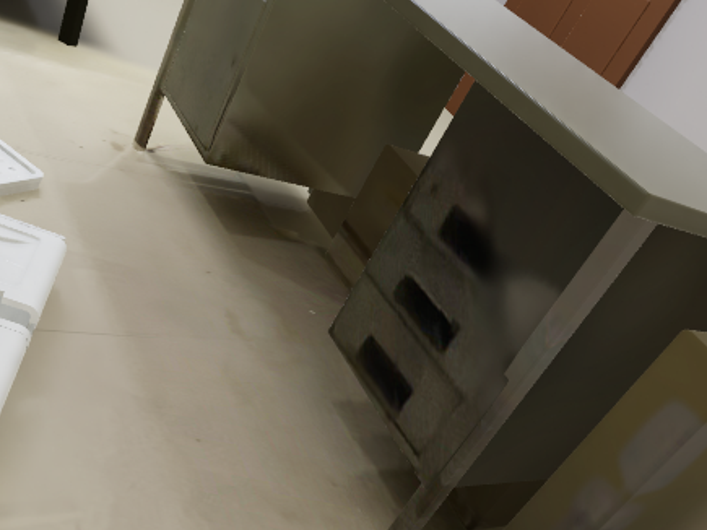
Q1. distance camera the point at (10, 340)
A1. 3.6ft

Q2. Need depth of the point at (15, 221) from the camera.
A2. 4.5ft

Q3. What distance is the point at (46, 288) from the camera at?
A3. 4.1ft

